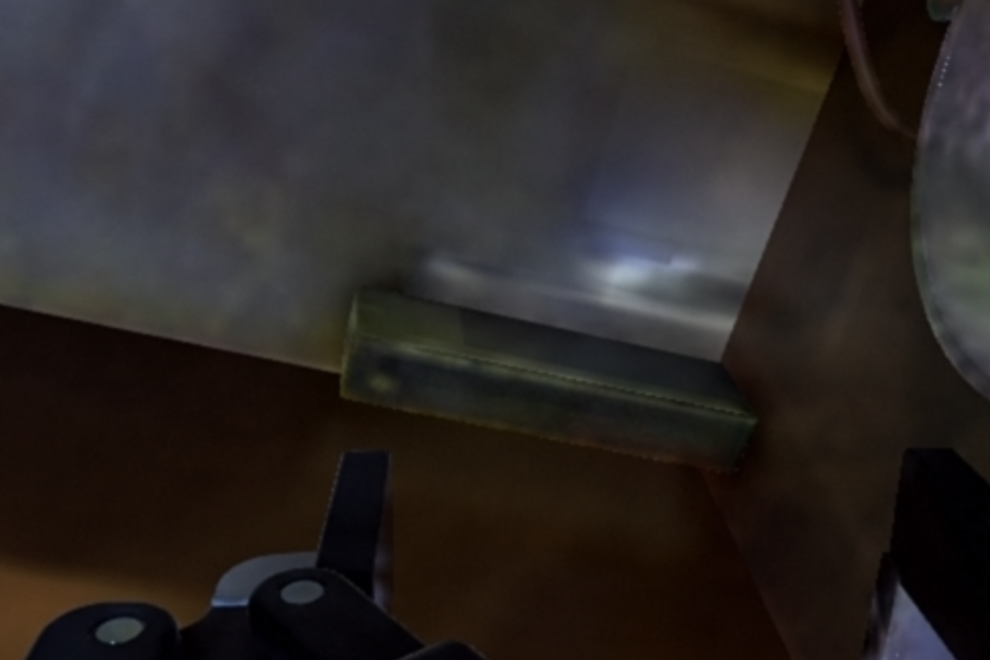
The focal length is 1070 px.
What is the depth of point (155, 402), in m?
0.31
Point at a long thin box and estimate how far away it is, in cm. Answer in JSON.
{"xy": [695, 428], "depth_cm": 32.6}
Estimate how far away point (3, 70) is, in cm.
30.6
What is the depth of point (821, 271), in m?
0.31
